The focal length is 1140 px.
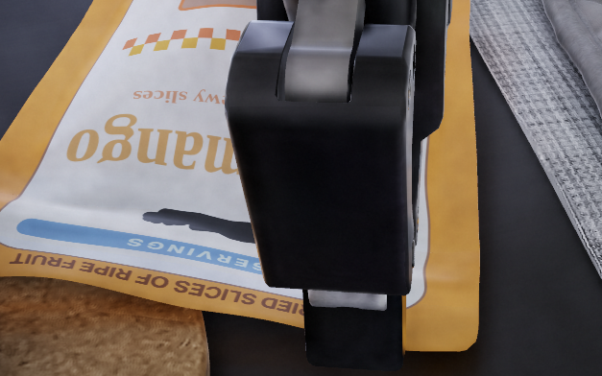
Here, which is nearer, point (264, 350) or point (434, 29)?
point (434, 29)

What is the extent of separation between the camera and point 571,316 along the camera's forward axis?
0.298 meters

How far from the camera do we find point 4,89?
0.403m

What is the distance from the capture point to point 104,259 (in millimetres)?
297

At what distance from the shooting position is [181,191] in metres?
0.327

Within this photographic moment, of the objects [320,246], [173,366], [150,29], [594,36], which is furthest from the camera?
[594,36]

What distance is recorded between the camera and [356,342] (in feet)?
0.824

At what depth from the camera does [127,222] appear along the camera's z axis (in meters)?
0.314

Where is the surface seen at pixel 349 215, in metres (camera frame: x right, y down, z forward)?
(0.008, 0.004, 0.186)

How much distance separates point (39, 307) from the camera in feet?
0.967

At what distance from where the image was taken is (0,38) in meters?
0.433

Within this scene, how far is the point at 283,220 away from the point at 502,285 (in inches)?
5.28

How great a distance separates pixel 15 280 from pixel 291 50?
0.524 feet

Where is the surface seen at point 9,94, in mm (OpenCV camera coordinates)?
(-102, -33, 400)

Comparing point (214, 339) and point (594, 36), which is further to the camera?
point (594, 36)

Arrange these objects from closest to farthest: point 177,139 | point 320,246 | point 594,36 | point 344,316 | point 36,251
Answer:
point 320,246
point 344,316
point 36,251
point 177,139
point 594,36

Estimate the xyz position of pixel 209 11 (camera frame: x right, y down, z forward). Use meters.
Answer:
(-0.029, -0.056, 0.359)

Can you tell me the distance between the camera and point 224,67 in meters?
0.344

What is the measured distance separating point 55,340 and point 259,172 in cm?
12.6

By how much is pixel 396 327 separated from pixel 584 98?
0.162 metres

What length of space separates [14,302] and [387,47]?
0.162 metres

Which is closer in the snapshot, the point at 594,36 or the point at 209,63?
the point at 209,63

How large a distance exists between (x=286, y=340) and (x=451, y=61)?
12.5 centimetres
